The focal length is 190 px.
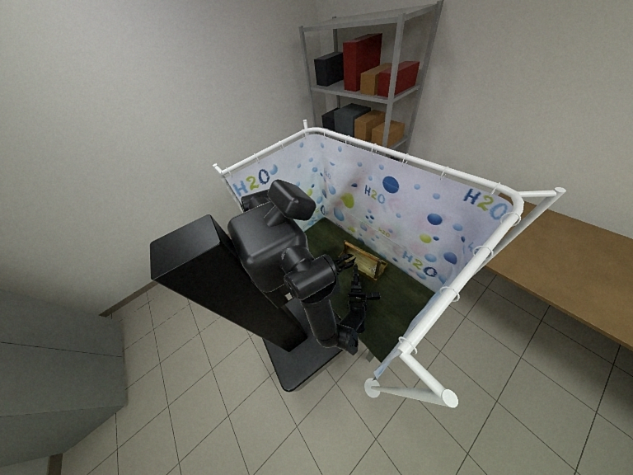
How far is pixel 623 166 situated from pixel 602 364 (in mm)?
1387

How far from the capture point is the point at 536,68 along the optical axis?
3.644 ft

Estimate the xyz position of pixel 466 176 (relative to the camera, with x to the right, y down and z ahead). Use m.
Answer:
(0.483, -0.196, 0.605)

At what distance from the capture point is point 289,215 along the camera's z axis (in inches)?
21.79

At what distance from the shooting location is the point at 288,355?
1408 mm

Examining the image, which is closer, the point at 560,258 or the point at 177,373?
the point at 560,258

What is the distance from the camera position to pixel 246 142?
2.157 m

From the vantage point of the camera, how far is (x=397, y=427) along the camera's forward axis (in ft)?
4.319

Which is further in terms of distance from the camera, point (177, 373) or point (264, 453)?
point (177, 373)

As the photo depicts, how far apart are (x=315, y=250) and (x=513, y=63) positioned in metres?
1.726

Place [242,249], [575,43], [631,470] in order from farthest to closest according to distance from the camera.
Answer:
[631,470]
[575,43]
[242,249]

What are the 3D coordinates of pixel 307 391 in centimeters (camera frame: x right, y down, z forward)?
(-7.7, 124.2, 151.4)

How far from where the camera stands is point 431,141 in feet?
5.864

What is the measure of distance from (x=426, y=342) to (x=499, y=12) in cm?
226.9

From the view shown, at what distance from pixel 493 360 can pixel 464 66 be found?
220.2 centimetres

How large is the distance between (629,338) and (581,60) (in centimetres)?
141.6

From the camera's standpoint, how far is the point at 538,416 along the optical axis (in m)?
1.250

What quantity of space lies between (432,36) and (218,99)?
1.813 metres

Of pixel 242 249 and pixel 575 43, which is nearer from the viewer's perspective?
pixel 242 249

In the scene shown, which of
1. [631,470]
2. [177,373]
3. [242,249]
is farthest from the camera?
[177,373]

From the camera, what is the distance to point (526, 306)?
1.646m

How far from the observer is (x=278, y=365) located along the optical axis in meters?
1.376

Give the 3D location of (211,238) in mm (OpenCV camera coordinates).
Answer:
(-283, 3, 504)
